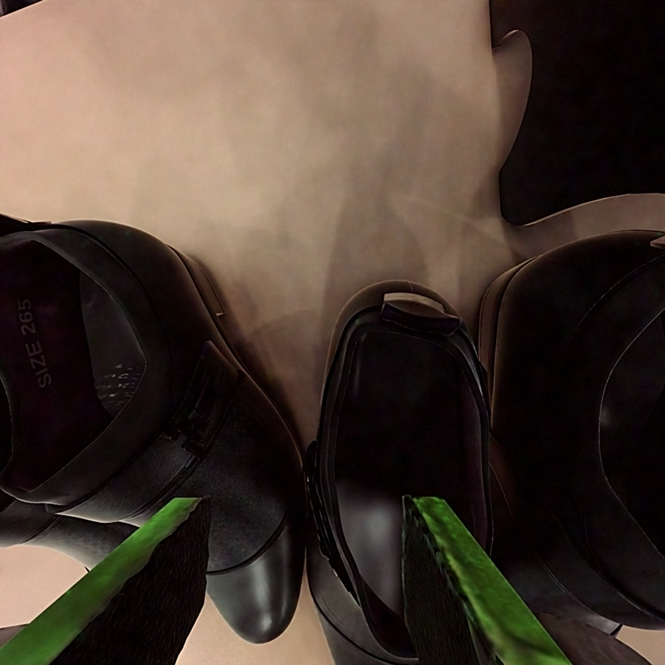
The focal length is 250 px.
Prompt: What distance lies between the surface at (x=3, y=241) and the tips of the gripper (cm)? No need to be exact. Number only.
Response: 16

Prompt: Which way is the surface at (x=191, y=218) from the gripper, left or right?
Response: left

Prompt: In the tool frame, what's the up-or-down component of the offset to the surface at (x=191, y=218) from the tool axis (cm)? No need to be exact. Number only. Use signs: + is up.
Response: +16

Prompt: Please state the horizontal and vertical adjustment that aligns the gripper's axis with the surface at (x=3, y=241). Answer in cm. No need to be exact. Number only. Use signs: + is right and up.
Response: [-12, +9]

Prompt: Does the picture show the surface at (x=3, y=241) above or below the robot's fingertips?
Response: above

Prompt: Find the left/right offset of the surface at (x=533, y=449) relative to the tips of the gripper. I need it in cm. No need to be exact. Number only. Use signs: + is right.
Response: +9

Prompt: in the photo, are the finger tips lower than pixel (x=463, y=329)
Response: yes

